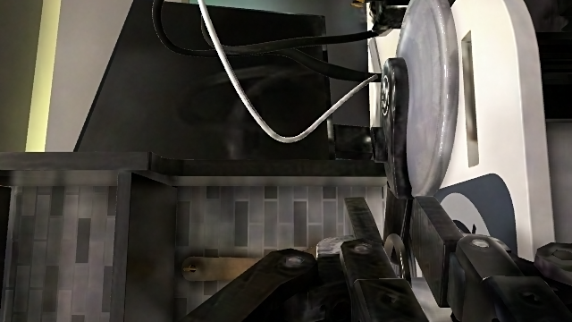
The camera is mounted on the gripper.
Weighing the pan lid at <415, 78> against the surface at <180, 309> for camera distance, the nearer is the pan lid at <415, 78>.
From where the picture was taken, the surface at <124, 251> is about 32.1 cm away.
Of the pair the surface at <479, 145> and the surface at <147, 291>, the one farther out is the surface at <147, 291>.
